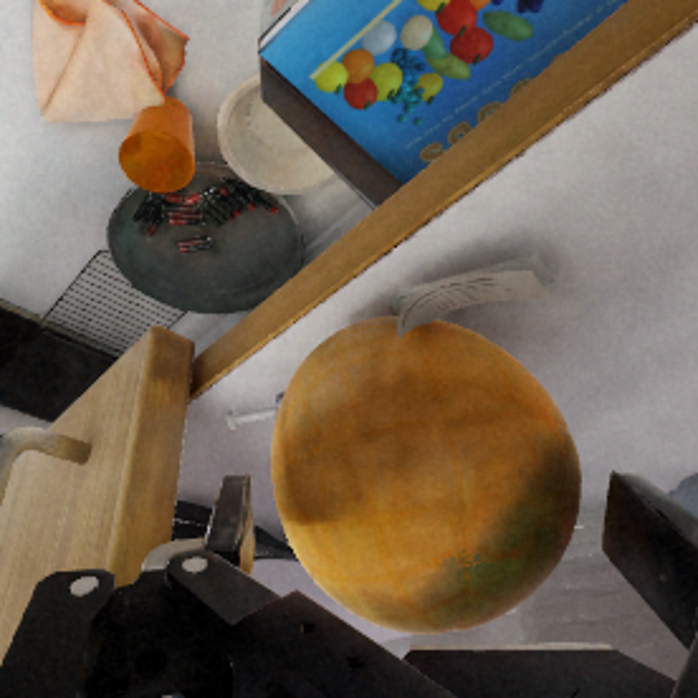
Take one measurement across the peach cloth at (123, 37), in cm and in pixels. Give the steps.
True span ~ 15.5 cm
Opposite edges: (30, 45), (184, 33)
Span in the image = sqrt((184 - 30)**2 + (45 - 33)**2) = 154 px
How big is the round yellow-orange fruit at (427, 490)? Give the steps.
True span ~ 8.3 cm
Opposite edges: (401, 291), (447, 632)
Span in the image = sqrt((447 - 401)**2 + (632 - 291)**2) = 344 px
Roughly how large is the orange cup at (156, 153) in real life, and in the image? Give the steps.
True span ~ 8.8 cm
Opposite edges: (156, 106), (156, 191)
Span in the image = 191 - 106 = 85 px
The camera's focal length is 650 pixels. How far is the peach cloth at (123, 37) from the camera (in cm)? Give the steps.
Distance from the camera = focal length * true span / span in the image = 650 * 15.5 / 154 = 65.4 cm
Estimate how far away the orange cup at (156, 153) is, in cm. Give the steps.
Distance from the camera = focal length * true span / span in the image = 650 * 8.8 / 85 = 67.3 cm
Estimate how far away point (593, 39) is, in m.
0.138
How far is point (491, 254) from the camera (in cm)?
17.1
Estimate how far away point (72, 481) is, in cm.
23.2
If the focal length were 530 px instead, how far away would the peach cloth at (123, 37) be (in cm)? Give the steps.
Distance from the camera = focal length * true span / span in the image = 530 * 15.5 / 154 = 53.3 cm
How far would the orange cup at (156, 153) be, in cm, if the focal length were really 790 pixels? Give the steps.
Distance from the camera = focal length * true span / span in the image = 790 * 8.8 / 85 = 81.8 cm
